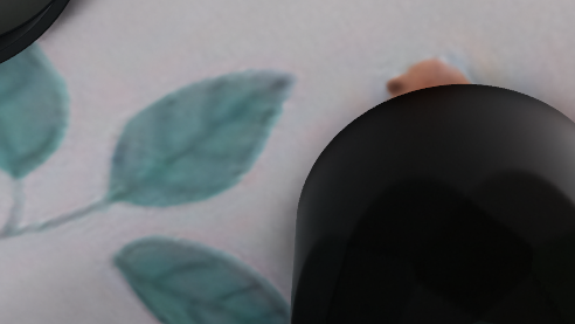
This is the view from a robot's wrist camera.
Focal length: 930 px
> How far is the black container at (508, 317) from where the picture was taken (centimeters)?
14.9 centimeters
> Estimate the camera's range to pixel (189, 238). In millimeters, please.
225 millimeters
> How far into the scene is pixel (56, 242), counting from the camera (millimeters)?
229 millimeters
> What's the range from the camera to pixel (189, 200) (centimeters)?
22.0 centimeters
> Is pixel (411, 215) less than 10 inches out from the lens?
yes
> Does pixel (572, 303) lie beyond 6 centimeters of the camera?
yes
